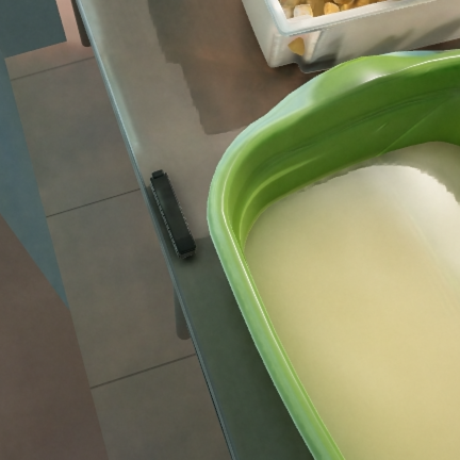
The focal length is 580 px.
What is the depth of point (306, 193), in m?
0.510
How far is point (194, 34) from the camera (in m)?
0.654
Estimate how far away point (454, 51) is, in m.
0.459
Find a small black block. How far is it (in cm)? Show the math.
Pixel: (165, 195)
Edges: (155, 171), (188, 255)
Apparent size = √((188 − 155)² + (255 − 171)²) = 90 px
True size ≈ 8.9 cm
Distance = focal length × true size / apparent size = 580 × 8.9 / 90 = 57.4 cm
